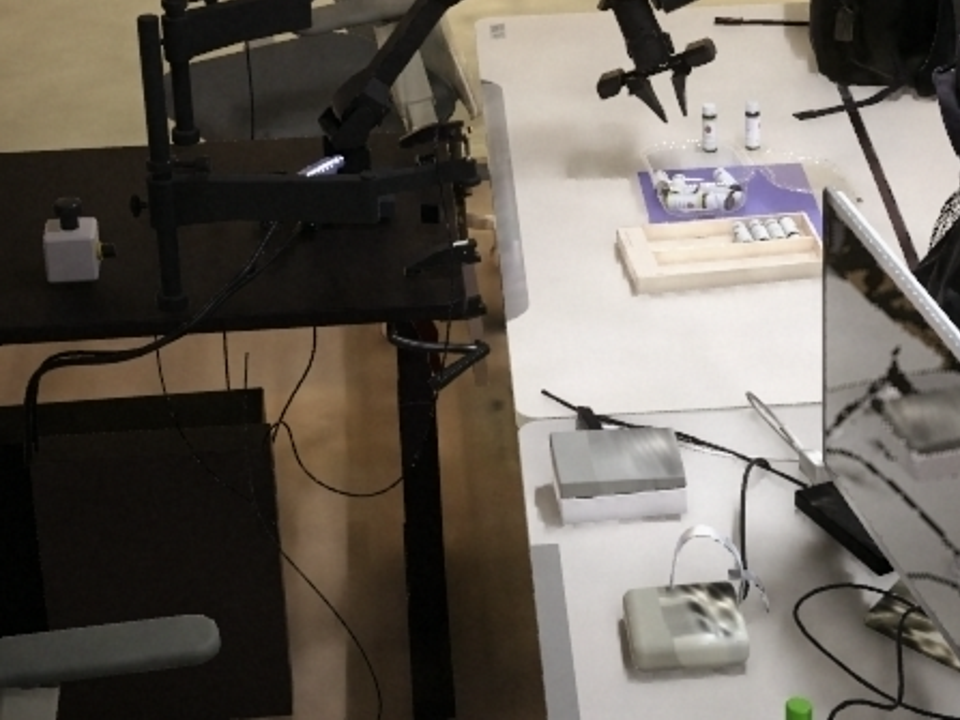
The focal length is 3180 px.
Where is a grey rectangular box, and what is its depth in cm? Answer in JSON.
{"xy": [630, 448], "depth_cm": 397.5}
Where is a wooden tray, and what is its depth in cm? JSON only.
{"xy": [690, 248], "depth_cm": 462.9}
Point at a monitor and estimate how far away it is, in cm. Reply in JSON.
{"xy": [883, 415], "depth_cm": 359.3}
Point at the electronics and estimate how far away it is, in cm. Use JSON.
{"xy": [716, 626], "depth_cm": 361.8}
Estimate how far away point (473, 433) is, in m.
5.753
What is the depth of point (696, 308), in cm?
450.6
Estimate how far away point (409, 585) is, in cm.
499.3
